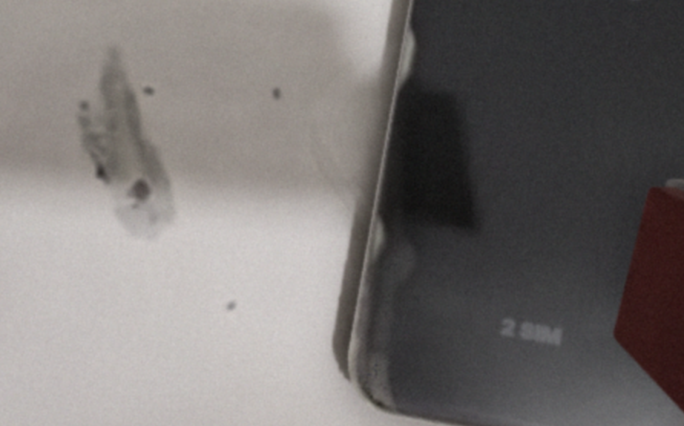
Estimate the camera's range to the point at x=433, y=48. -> 4.6 in
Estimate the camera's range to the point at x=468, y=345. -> 4.5 in
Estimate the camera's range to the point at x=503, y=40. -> 4.6 in
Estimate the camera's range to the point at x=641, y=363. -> 3.0 in
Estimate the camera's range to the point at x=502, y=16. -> 4.6 in
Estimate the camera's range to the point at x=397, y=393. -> 4.5 in
